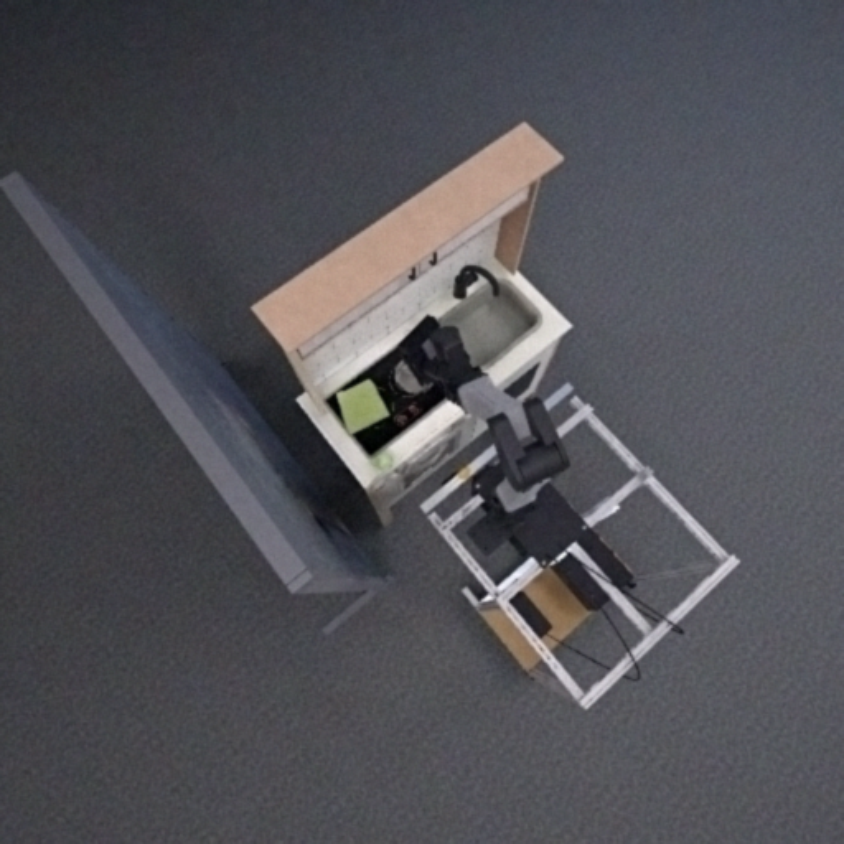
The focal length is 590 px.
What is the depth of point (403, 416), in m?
1.378
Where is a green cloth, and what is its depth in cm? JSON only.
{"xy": [361, 407], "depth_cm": 137.8}
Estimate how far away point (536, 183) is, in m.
1.178
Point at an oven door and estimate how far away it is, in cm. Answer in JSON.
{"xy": [394, 487], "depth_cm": 155.7}
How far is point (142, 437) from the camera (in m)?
2.083
